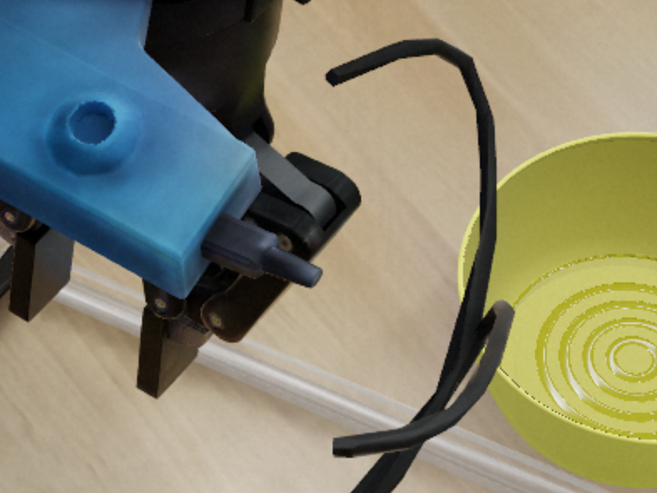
In the actual world, the spot at pixel 213,470 is how far from the yellow bowl located at 639,316? No need to be exact. Answer in a sentence.

A string stretched from the spot at pixel 213,470 to the yellow bowl located at 639,316 would measure 15 cm.

please estimate depth for the spot at pixel 417,360
No need to be exact. Answer in a sentence.

The depth of the spot at pixel 417,360 is 119 cm.

I'd like to know the distance between the spot at pixel 570,112 and the spot at pixel 94,268. No need to be exact. Answer in a sentence.

distance from the spot at pixel 570,112 to the spot at pixel 94,268 is roughly 17 cm

Tell me the distance from the camera to the yellow bowl located at 639,316. No need to be exact. Answer in a sentence.

Measured from the camera, the yellow bowl located at 639,316 is 120 cm away.

Please report the distance between the lens and the spot at pixel 94,268. No need to be exact. Answer in a sentence.

By my estimate, the spot at pixel 94,268 is 121 cm from the camera.

Work out how far the spot at pixel 405,0 is from the camera's viewpoint. No need to be exact. Answer in a sentence.

The spot at pixel 405,0 sits 128 cm from the camera.

Let me know the depth of the spot at pixel 570,112. No need to be exact. Answer in a sentence.

From where the picture was taken, the spot at pixel 570,112 is about 126 cm away.

